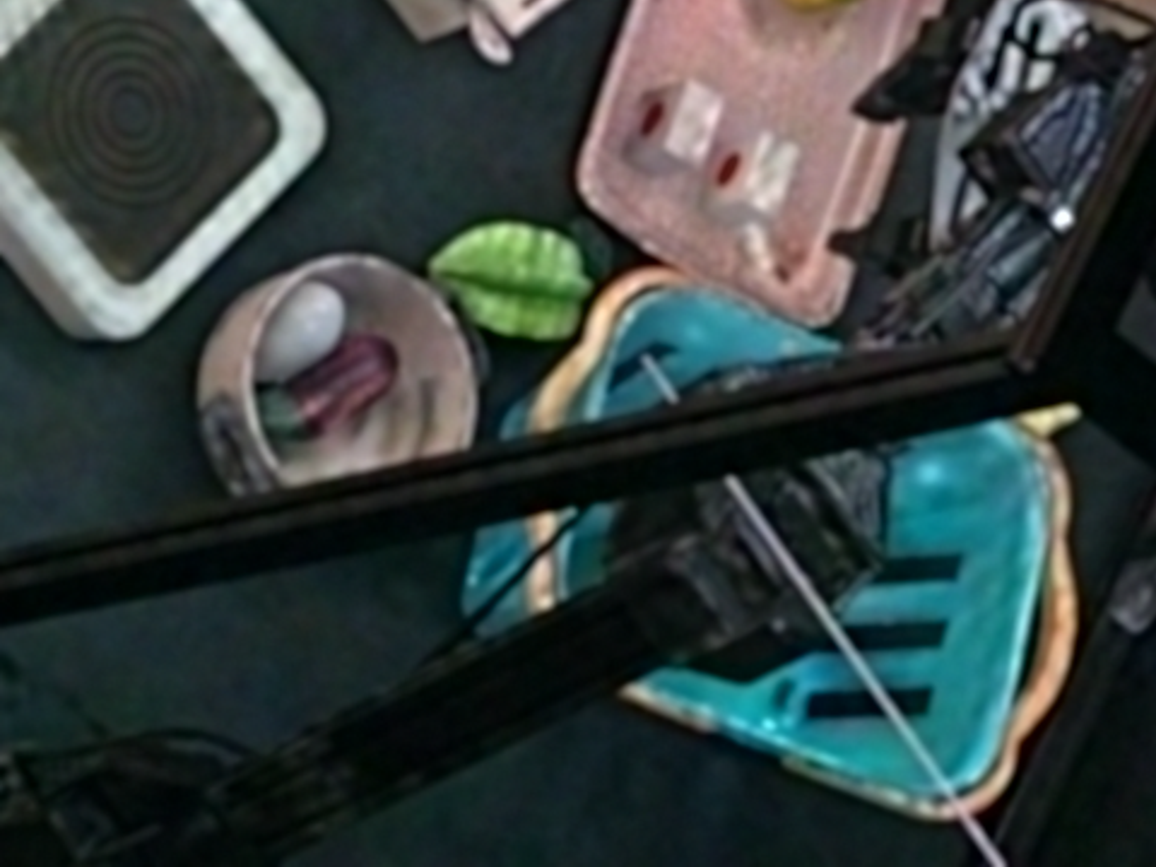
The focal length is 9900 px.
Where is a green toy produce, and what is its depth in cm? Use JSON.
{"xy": [504, 275], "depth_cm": 428.3}
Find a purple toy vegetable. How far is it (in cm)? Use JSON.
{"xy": [311, 400], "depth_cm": 422.5}
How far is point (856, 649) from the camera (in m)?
4.412
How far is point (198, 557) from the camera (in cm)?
330.9
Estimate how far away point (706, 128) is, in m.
4.358
